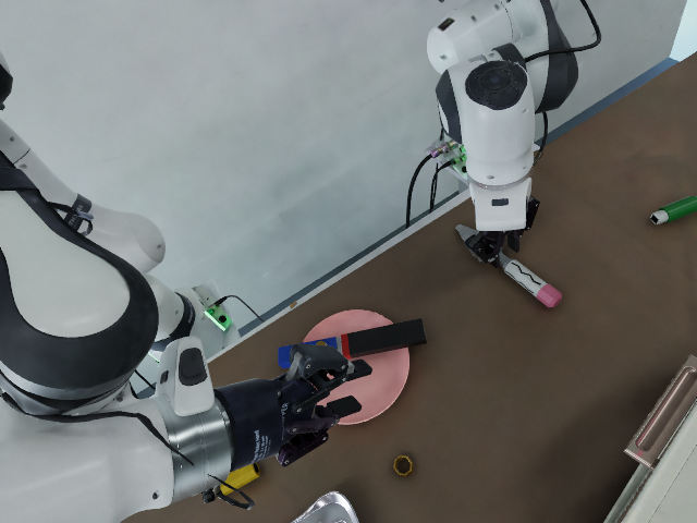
Operator: What is the direct line distance between the sheath near [400, 333] and the tool handle near [530, 278] (m)? A rough figure will do.
Robot: Around 0.24 m
Operator: Pick the farther one: the point at [328, 217] or the tool handle near [530, 278].
Robot: The point at [328, 217]
Operator: camera to the green handle near [679, 211] distance pls
[m] A rough figure will do.
Robot: Around 0.74 m
Operator: I need the actual distance from the green handle near [679, 211] to the pommel near [548, 291], not the on-screen one. [m] A rough figure will do.
Robot: Around 0.25 m
Operator: How far into the scene is the pommel near [548, 291], counting from the camera (m)? A rough figure will do.
Robot: Around 0.72 m
Operator: I want the one farther from the camera, the point at [588, 0] or the sheath near [400, 333].
Robot: The point at [588, 0]
